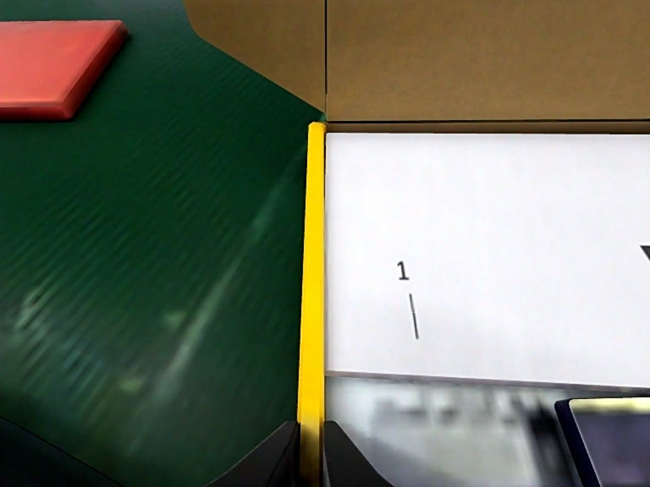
(1) At what distance from the camera does the surface at (613, 378) appear?
Solution: 84 millimeters
(2) For my depth test, please say which of the surface at (591, 441) and the surface at (230, 83) is the farther object.
Solution: the surface at (230, 83)
(3) Kindly provide the distance between the surface at (430, 40) and the surface at (569, 374).
Solution: 114 millimeters
(4) Depth comparison between the surface at (430, 40) and the surface at (4, 273): which is farther?
Solution: the surface at (4, 273)
(5) Tell me how far it is between the surface at (628, 319) and the surface at (591, 441).
Solution: 39 millimeters
(6) Report the depth value at the surface at (628, 319).
Solution: 92 millimeters
(7) The surface at (230, 83) from the surface at (613, 378), distance?
Solution: 267 millimeters
(8) Can you tell how far the surface at (569, 374) is from the camera?
Solution: 84 millimeters
